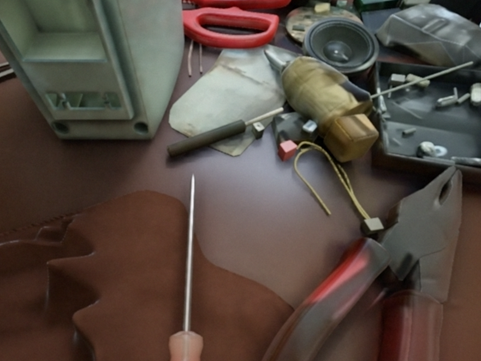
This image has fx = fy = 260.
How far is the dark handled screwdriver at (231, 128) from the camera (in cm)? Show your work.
Physical span ≈ 8.7 cm
Endpoints: (168, 152), (283, 110)
Span in pixels = √((283 − 168)² + (152 − 110)²) = 122 px
Distance from the camera = focal length × physical span ÷ span in pixels = 260 × 8.7 ÷ 122 = 18.5 cm
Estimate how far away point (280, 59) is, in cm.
20.9
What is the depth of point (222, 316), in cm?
12.9
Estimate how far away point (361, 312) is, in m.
0.135
